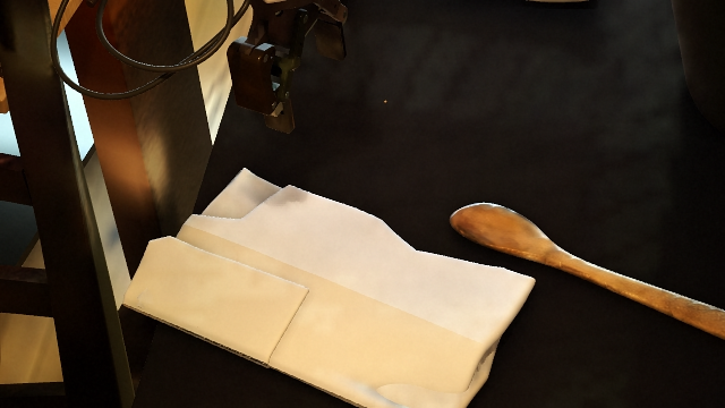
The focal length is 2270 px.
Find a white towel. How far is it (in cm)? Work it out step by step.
Location: (246, 271)
Edge pixels: (176, 236), (492, 360)
Apparent span = √((492 − 176)² + (360 − 236)²) = 339 px
Real span ≈ 27.5 cm
Depth = focal length × real span / apparent span = 2270 × 27.5 / 339 = 184.1 cm
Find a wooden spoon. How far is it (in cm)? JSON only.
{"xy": [496, 231], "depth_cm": 182.1}
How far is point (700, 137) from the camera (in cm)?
187.2
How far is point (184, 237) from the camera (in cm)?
181.9
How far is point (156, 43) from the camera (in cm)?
231.3
